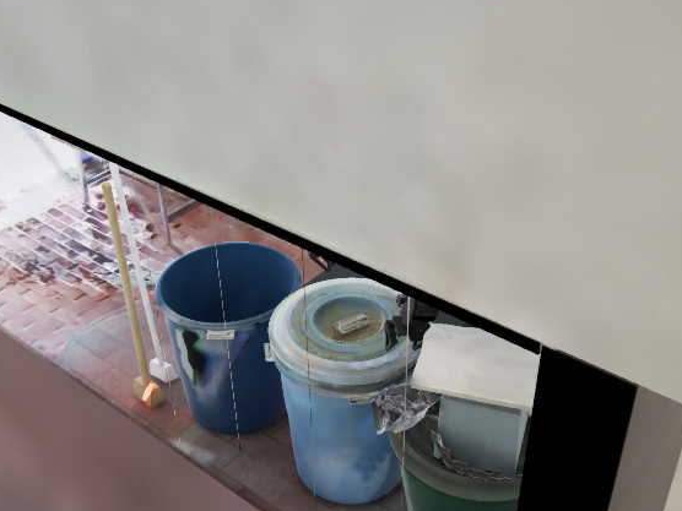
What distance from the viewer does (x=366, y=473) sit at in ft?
8.440

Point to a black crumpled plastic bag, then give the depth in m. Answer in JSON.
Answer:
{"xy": [393, 413], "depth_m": 2.119}

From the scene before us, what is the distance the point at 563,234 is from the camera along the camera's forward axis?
1446mm

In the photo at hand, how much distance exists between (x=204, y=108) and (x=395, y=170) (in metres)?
0.532

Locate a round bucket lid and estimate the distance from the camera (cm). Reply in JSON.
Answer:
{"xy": [347, 390], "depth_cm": 233.3}

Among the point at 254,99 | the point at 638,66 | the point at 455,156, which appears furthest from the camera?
the point at 254,99

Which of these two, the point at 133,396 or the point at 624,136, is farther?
the point at 133,396

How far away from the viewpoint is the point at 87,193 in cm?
420.5

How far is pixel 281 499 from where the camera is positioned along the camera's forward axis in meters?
2.687

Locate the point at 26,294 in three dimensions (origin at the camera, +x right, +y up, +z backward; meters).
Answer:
(-1.339, -0.167, -3.613)

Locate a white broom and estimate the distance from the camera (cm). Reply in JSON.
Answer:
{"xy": [161, 368], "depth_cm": 311.6}

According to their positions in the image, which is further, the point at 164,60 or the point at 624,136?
the point at 164,60

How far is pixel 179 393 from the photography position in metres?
3.093

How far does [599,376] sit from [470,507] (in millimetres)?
713

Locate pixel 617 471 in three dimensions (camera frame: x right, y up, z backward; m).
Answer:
(0.520, -0.406, -1.612)

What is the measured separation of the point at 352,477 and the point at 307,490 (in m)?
0.214

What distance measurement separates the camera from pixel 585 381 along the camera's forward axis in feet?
5.118

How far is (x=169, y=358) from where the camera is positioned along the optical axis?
128.21 inches

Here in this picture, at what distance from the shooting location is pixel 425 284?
171.7 cm

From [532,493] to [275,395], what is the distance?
125.4 cm
